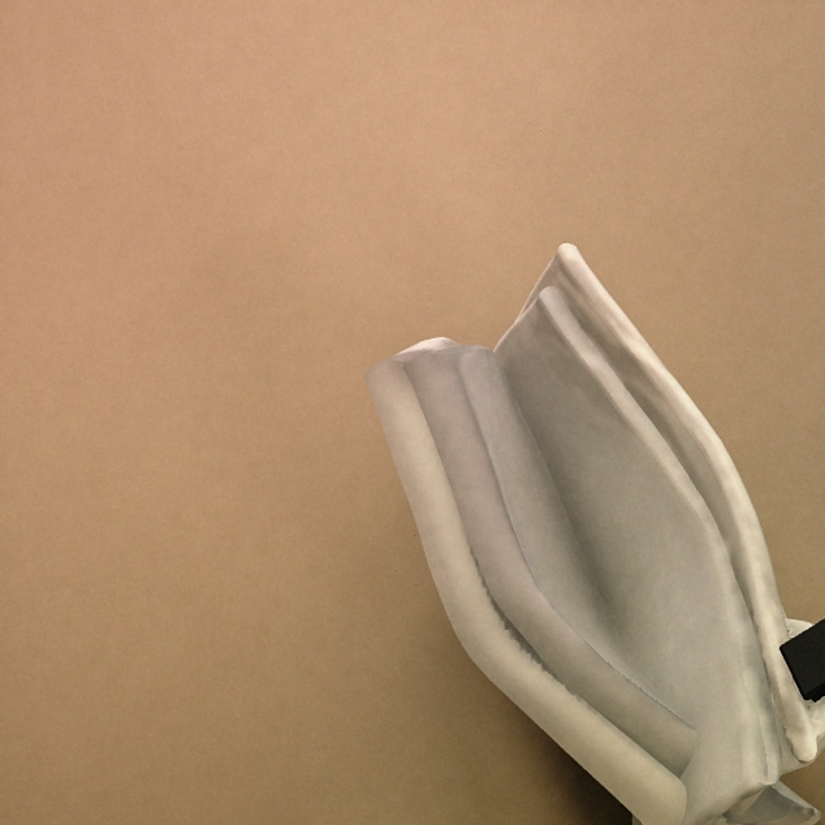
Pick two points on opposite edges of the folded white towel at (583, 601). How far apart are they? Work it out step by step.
True size: about 8.2 cm
Edge pixels: (480, 668), (748, 495)
Size in the image = sqrt((748 - 480)^2 + (668 - 495)^2) = 319 px
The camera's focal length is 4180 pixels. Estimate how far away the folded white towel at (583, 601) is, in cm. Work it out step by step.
Distance = focal length * true size / size in the image = 4180 * 8.2 / 319 = 107.4 cm
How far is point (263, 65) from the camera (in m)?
1.207
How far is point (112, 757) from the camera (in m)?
1.130
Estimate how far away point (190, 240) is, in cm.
118.6
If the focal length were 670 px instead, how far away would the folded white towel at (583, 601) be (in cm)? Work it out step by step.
Distance = focal length * true size / size in the image = 670 * 8.2 / 319 = 17.2 cm
